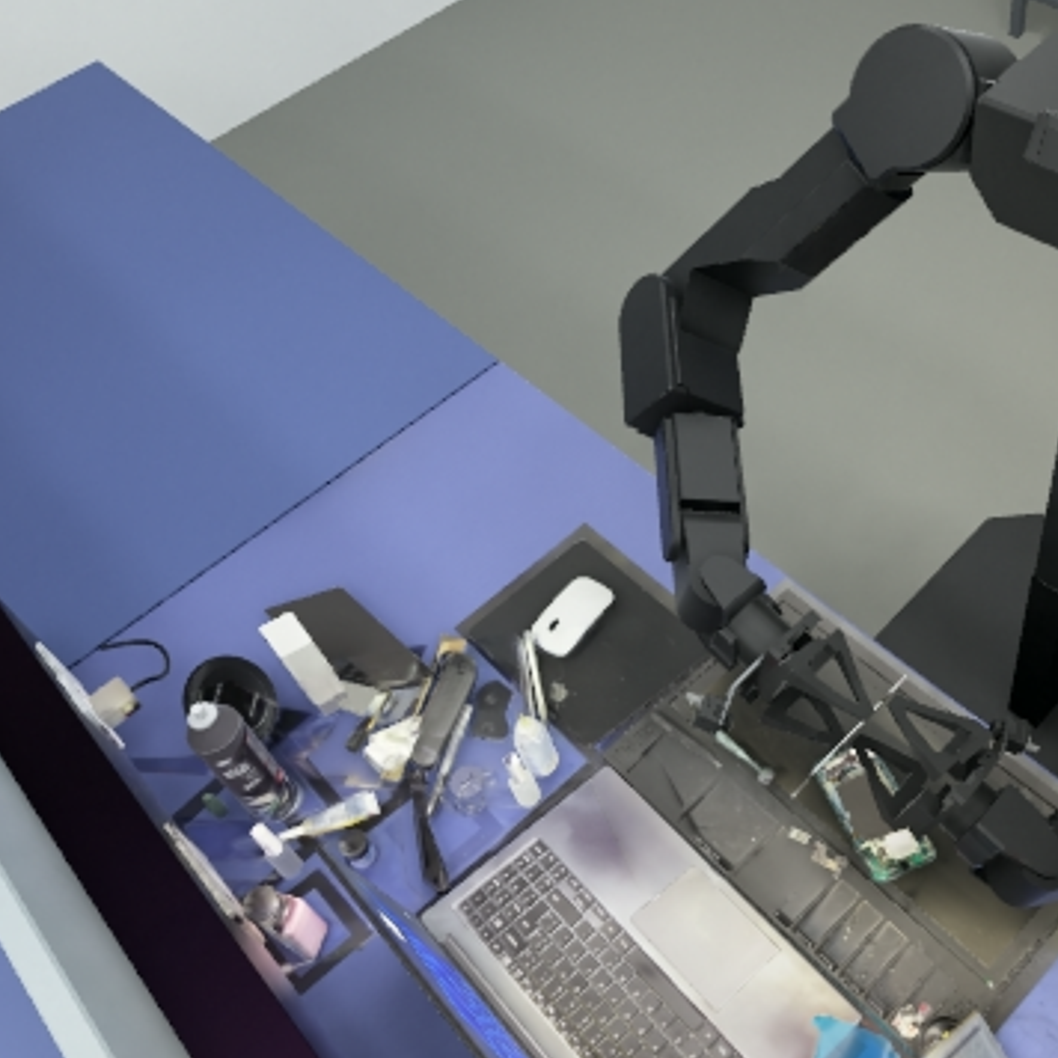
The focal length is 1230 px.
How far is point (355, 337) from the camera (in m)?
1.807
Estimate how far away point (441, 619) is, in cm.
146.8
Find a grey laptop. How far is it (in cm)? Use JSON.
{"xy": [527, 934], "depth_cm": 118.7}
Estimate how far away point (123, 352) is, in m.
1.852
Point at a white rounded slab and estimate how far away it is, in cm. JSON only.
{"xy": [572, 616], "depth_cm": 141.5}
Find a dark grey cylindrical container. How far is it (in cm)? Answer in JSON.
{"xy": [248, 783], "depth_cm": 126.2}
